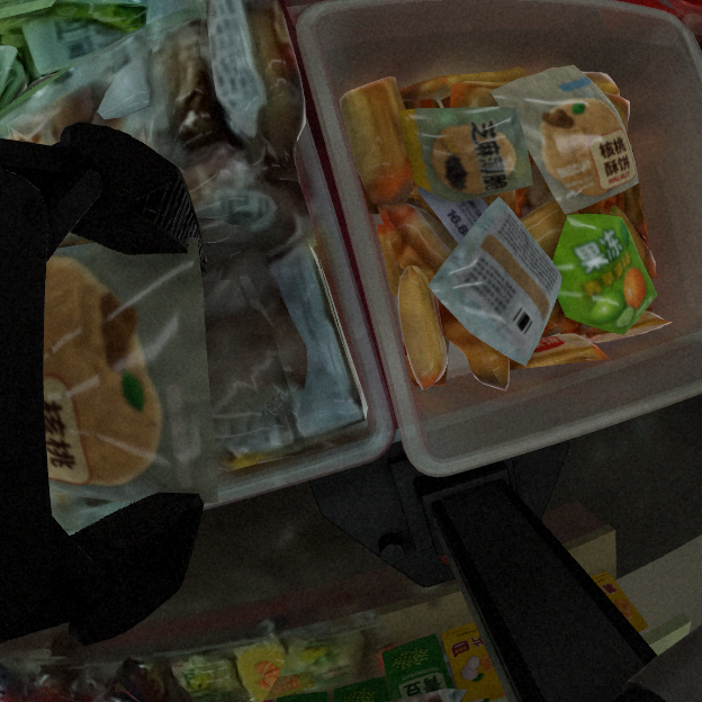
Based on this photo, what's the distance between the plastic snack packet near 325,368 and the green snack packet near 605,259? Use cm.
24.1 cm or so.
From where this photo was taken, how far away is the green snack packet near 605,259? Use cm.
Roughly 30.5 cm from the viewpoint.
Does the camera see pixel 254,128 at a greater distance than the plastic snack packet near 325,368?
No
